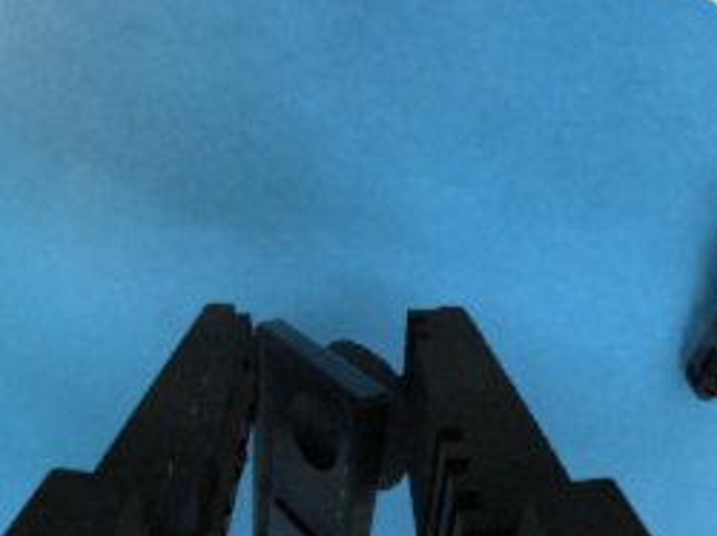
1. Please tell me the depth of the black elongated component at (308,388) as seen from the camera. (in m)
Roughly 0.062 metres
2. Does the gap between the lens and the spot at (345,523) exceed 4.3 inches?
Nope
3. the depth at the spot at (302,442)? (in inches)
Roughly 2.6 inches
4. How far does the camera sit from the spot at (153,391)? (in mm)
Roughly 49 millimetres
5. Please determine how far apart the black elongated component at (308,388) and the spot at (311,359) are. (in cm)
Roughly 0.6 centimetres
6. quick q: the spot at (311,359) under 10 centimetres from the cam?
Yep
